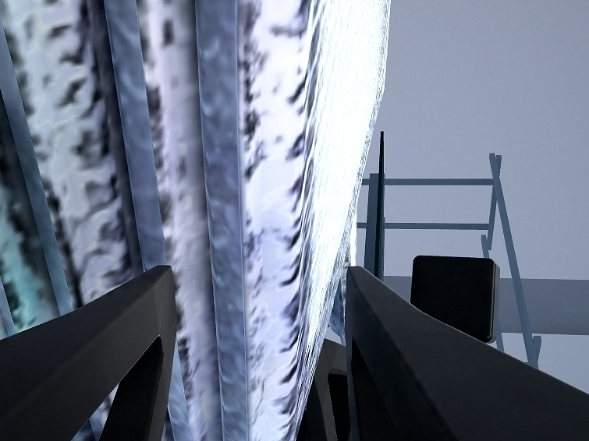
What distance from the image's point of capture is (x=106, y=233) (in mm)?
140

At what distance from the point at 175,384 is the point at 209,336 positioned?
0.064ft

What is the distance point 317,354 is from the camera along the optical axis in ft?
0.67

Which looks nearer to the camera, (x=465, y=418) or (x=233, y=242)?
(x=465, y=418)

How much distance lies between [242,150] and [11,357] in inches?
2.08

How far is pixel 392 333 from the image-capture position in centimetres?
8.6

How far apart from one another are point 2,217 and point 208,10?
6.1 centimetres

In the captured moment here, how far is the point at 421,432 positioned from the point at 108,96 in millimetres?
88

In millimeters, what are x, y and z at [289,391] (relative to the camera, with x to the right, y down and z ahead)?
(-1, 41, 165)

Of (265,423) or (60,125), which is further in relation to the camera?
(265,423)

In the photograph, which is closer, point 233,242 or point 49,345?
point 49,345

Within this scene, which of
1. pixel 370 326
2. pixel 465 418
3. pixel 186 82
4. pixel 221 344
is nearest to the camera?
pixel 465 418

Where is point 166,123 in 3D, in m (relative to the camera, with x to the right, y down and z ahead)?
(-0.022, -0.017, 0.122)

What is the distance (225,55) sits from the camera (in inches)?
4.46

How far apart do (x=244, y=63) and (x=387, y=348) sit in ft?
0.16

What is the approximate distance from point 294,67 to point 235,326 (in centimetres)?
6.0

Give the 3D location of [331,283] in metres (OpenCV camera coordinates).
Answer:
(0.012, 0.020, 0.219)

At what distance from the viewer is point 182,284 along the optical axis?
144 millimetres

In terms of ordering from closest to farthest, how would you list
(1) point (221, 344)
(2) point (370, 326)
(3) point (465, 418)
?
(3) point (465, 418)
(2) point (370, 326)
(1) point (221, 344)

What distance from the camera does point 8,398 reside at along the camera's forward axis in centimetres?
6.6

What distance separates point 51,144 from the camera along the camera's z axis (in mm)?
123

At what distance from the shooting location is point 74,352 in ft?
0.26

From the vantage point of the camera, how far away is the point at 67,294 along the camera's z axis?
5.84 inches
